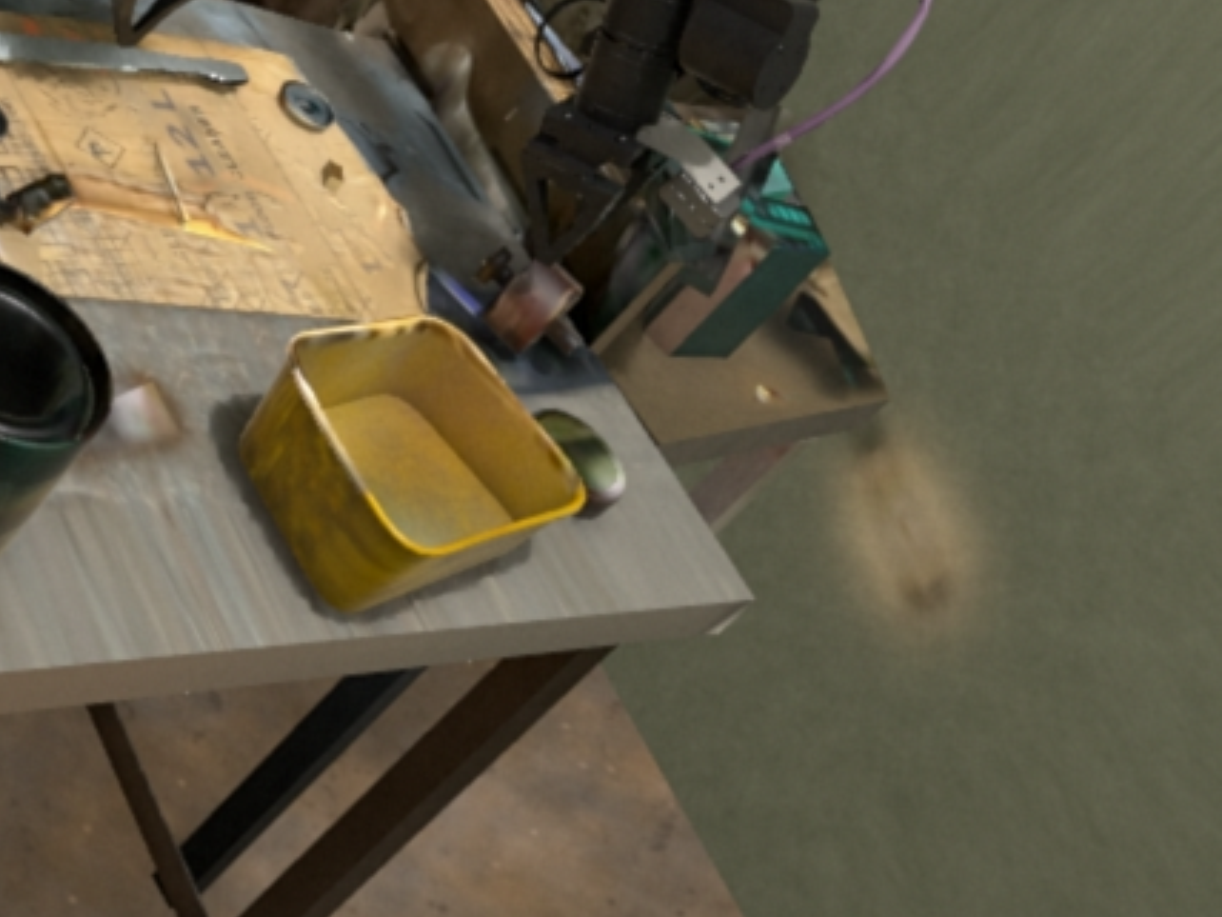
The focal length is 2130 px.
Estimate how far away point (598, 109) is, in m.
1.372
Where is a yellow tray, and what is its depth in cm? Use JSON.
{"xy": [446, 469], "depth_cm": 130.7}
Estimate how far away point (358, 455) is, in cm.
126.5
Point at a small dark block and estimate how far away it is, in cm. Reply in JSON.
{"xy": [44, 189], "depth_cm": 126.6}
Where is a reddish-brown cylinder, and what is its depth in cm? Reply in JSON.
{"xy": [529, 315], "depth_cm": 142.5}
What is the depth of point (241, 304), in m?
1.310
